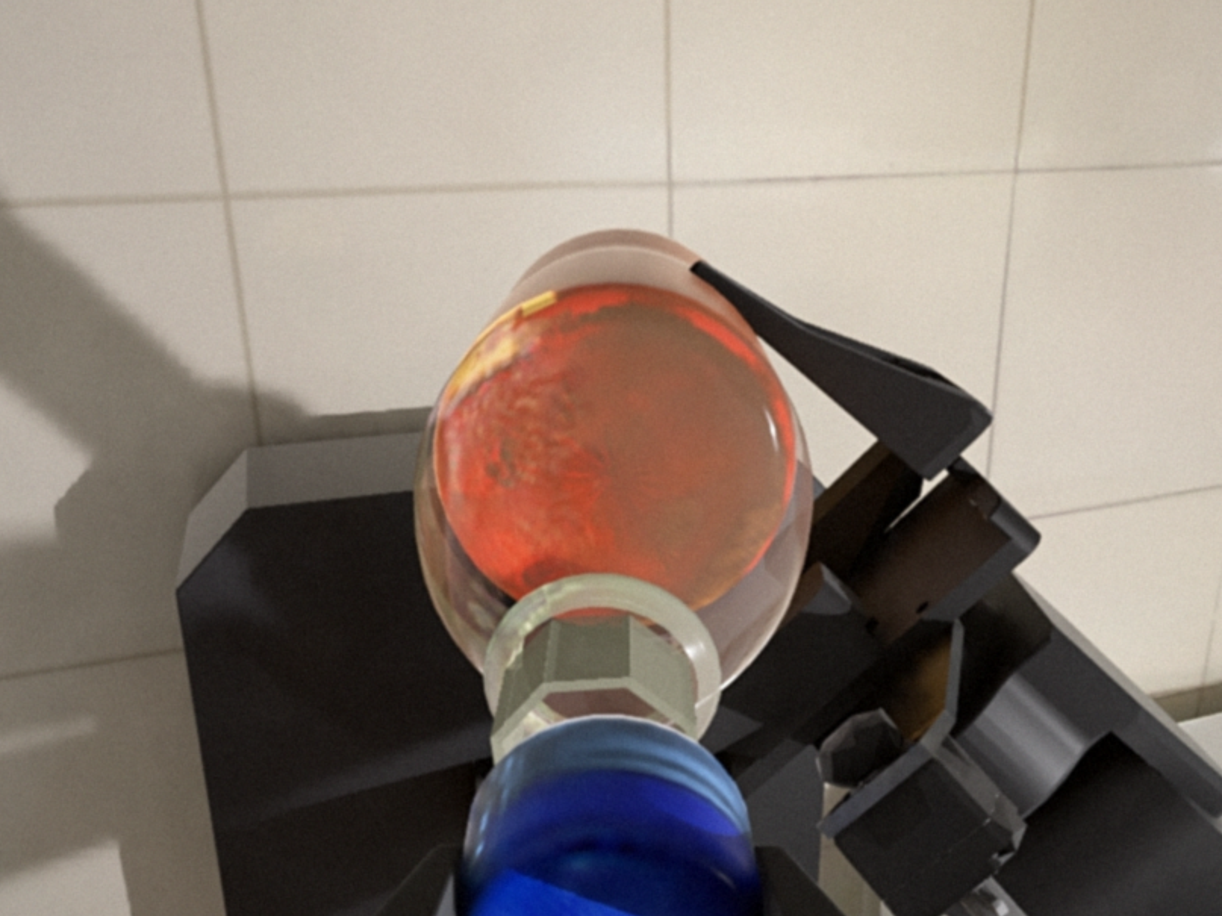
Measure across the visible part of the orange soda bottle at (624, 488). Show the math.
Physical size ≈ 7.2 cm
Endpoints: (415, 510), (811, 469)
Apparent size = √((811 - 415)² + (510 - 469)²) = 398 px
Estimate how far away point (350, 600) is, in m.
0.816
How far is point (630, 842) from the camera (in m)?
0.091
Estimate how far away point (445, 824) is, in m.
0.906
